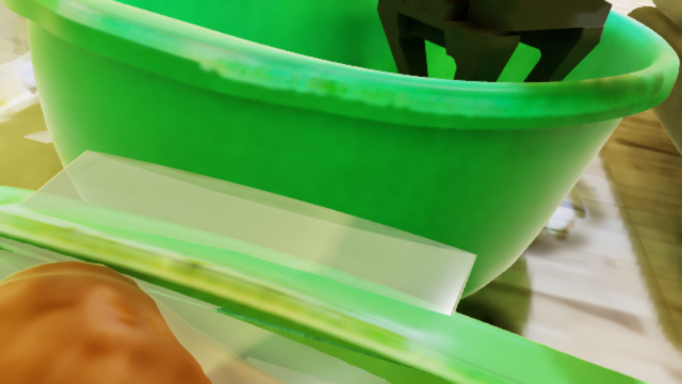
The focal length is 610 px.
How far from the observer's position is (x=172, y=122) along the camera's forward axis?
22.7 centimetres

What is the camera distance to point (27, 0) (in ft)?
0.759

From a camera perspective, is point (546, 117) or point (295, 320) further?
point (546, 117)

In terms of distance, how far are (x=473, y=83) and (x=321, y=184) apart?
0.217 feet

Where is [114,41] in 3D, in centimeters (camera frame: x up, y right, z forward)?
(4.8, -7.2, 19.4)

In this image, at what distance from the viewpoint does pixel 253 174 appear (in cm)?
22.8

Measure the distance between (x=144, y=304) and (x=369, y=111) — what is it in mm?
92

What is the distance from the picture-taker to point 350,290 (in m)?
0.149

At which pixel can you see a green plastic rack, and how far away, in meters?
(396, 344), 0.133 meters

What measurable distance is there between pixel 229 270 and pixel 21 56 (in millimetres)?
370

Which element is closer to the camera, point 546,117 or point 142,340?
point 142,340

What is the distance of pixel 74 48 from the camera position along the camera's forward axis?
238 millimetres

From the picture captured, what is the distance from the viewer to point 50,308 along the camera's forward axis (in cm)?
12.9

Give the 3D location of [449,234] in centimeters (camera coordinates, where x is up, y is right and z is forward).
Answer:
(-1.8, 4.5, 25.3)

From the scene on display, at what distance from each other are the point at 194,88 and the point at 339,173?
0.060 meters

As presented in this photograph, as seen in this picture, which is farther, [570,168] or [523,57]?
[523,57]

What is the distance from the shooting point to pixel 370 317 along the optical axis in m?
0.139

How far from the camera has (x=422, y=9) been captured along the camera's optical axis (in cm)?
24.7
